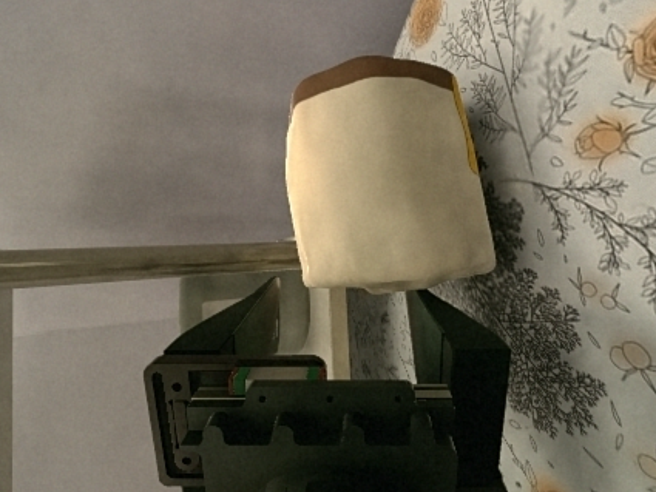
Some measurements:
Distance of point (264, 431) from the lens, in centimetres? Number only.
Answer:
10.5
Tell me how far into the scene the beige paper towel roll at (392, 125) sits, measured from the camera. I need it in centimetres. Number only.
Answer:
15.0
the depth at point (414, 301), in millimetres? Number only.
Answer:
167
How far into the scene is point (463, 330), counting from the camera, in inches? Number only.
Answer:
4.9
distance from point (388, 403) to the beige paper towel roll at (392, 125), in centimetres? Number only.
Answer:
11.6
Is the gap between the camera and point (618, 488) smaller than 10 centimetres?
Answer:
No
